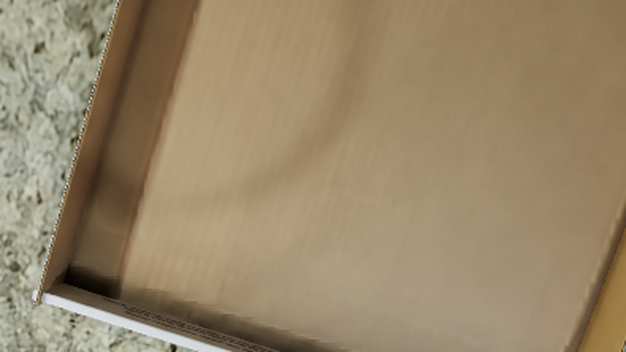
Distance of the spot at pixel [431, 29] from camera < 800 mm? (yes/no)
yes

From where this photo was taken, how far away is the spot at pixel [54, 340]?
The camera is 518 mm from the spot at pixel [54, 340].

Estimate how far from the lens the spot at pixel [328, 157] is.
Close to 514 mm.

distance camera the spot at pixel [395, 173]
Roughly 517 mm.

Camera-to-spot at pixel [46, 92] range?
The spot at pixel [46, 92] sits about 503 mm away.

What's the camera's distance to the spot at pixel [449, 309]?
527 mm, roughly.

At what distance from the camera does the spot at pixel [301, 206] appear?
I'd say 516 mm.

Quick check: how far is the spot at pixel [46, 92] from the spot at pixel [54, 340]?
approx 153 mm

